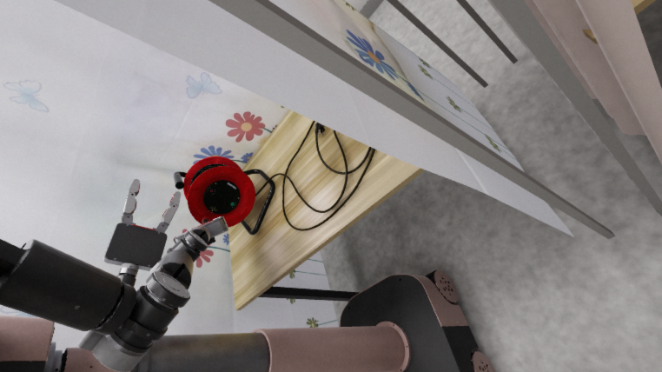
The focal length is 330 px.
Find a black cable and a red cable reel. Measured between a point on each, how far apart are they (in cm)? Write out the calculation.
Black cable: at (320, 128), depth ≈ 108.6 cm
Red cable reel: at (209, 193), depth ≈ 117.4 cm
Offset in the image plane ≈ 44.8 cm
Depth offset = 117.4 − 108.6 = 8.8 cm
Distance = √(offset in the image plane² + depth offset²) = √(44.8² + 8.8²) = 45.7 cm
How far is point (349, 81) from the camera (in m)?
0.352
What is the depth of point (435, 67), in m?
1.742
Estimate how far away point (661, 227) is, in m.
0.960
